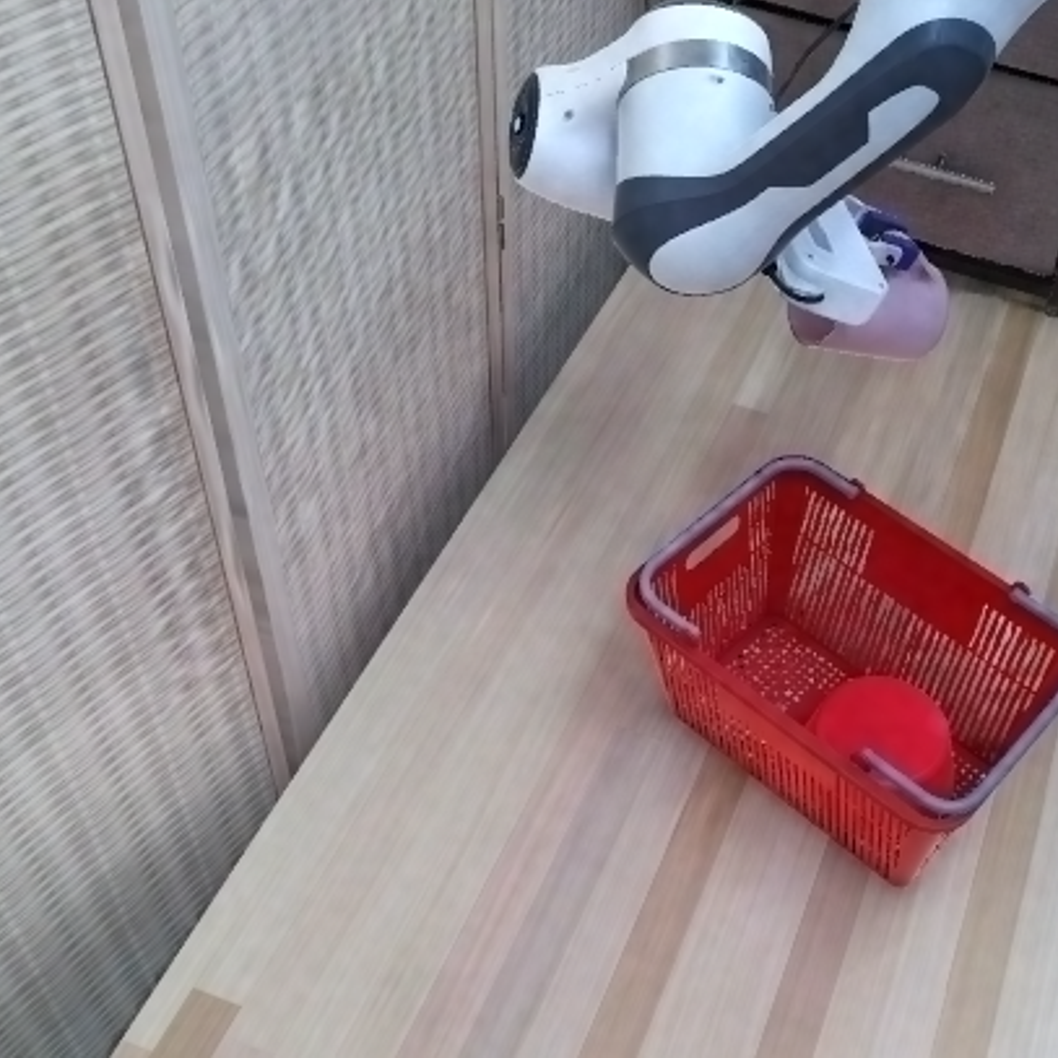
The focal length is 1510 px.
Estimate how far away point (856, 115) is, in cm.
78.5
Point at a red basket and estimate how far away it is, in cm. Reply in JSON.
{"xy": [921, 583], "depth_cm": 109.3}
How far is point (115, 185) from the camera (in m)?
0.738
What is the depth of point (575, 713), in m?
1.117
